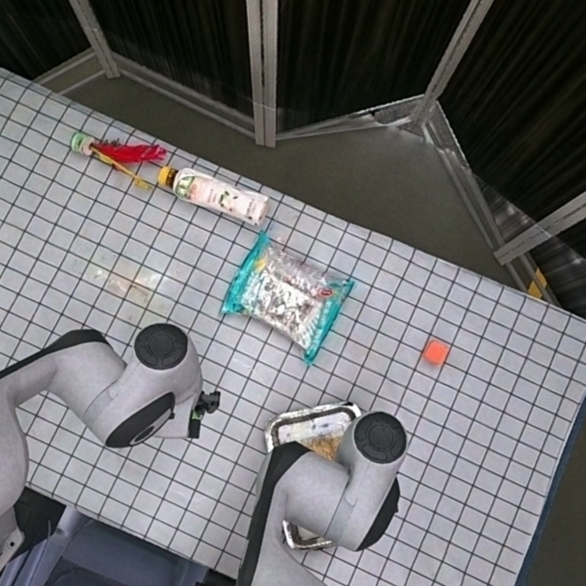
Operator: What's the spatial distance between the white bottle at (208, 191) and pixel (504, 83)? Roughly is fine. Spell it out.
Robot: Seventy-nine centimetres.
Operator: Say the depth of pixel (12, 539). Roughly is fine. Spell it out.
Robot: One hundred twenty-one centimetres.
Operator: Which of these is closer to the viewer: the white bottle at (208, 191) or pixel (504, 83)?
Robot: The white bottle at (208, 191).
